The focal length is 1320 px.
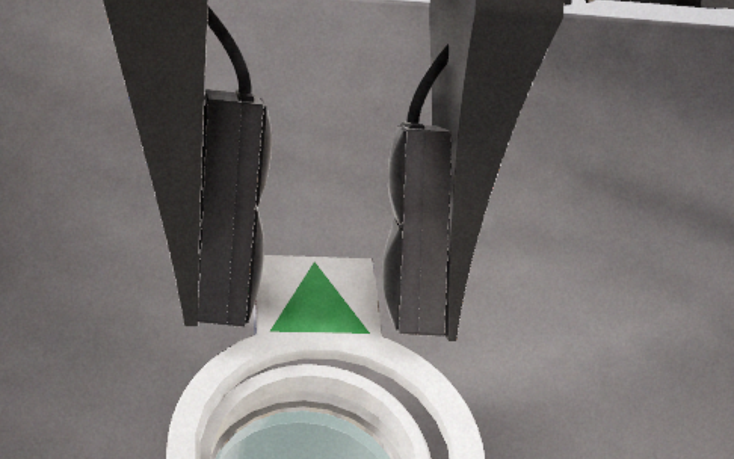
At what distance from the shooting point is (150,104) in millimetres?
245

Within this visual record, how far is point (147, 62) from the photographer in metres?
0.241

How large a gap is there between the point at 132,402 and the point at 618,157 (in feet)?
0.552

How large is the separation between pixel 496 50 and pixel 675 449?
141mm

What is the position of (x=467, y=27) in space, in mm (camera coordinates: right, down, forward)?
(19, -39, 252)

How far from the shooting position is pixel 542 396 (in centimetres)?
34.6

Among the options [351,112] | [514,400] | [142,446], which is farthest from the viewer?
[351,112]

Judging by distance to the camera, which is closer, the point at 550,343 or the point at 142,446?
the point at 142,446

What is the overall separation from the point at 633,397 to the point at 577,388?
0.051ft

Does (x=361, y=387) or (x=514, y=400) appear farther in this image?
(x=514, y=400)

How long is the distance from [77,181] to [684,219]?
0.579 ft

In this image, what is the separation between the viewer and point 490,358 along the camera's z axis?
1.150 feet

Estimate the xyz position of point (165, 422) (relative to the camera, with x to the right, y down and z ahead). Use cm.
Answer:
(-4.9, 4.6, 32.4)

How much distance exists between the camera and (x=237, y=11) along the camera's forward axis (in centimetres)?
41.7

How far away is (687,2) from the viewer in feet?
0.879

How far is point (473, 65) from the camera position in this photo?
0.828ft

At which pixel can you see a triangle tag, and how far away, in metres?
(334,289), 0.282 metres

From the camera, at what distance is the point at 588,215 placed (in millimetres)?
388
